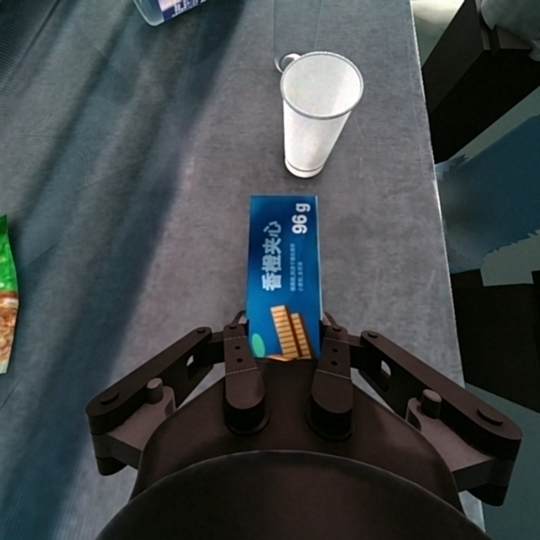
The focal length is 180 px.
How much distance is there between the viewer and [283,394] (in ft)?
0.209

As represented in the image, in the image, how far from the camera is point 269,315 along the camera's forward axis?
12.4 cm

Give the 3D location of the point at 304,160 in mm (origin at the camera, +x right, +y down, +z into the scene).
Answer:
(40, -126, 203)

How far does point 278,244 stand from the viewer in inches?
5.24

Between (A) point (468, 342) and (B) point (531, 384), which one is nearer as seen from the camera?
(B) point (531, 384)

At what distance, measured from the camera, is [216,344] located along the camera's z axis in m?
0.104

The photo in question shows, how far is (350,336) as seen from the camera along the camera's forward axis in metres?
0.109

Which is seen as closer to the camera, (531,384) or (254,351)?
(254,351)

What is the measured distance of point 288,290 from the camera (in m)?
0.127

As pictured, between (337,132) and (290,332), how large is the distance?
19.3 cm

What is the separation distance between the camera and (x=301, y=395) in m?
0.063

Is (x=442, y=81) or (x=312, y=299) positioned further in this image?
(x=442, y=81)

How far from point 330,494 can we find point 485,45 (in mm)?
555

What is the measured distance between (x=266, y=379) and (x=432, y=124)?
1.947ft

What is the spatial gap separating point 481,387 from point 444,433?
317 millimetres

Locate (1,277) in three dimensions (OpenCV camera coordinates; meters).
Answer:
(-0.308, 0.008, 0.202)

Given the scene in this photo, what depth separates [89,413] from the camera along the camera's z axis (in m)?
0.056
